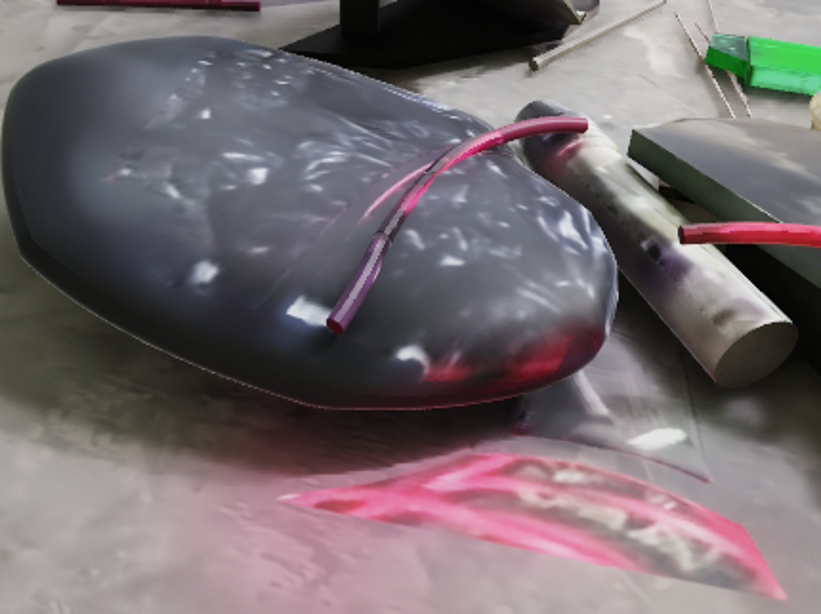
The black bag length?
[A] 13.5 in
[B] 5.1 in
[C] 3.1 in
[D] 8.3 in
=> D
Depth-wise, which is further back, the black bag or the green lighter?
[A] the black bag
[B] the green lighter
=> B
